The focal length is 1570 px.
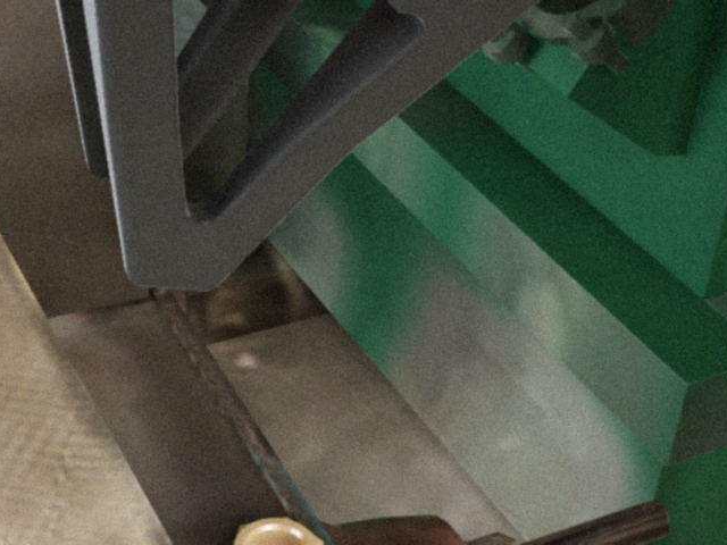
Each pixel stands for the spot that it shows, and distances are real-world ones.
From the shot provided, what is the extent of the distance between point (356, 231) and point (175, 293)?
0.238 metres

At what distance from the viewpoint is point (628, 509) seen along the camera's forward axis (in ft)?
1.306

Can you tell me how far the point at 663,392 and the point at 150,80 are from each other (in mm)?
842

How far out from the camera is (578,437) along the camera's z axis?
1256mm

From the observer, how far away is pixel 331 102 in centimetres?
22.9

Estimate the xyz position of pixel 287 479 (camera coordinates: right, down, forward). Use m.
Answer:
(-0.016, 0.043, 0.323)

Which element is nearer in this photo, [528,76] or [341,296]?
[528,76]

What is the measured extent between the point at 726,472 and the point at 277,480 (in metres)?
0.947

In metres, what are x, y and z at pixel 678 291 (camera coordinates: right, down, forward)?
(0.218, 0.013, 1.081)

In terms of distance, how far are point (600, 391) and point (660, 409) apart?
66 mm

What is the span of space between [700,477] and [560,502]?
0.476 ft

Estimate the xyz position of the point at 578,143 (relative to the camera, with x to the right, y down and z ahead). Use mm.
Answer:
(160, -96, 1164)

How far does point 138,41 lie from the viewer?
0.683ft

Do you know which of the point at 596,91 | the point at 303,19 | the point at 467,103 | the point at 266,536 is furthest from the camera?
the point at 303,19

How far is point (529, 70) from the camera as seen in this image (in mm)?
1018

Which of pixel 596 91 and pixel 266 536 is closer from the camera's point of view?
pixel 266 536

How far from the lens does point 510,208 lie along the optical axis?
115.3 cm

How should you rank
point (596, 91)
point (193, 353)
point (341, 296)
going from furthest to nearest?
1. point (341, 296)
2. point (596, 91)
3. point (193, 353)

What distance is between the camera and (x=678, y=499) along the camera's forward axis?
1200 mm

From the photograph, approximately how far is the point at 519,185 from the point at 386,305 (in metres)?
0.353

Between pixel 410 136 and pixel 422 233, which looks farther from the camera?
pixel 422 233

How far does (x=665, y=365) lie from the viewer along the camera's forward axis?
1012 mm

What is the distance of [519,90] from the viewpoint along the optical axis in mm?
1218
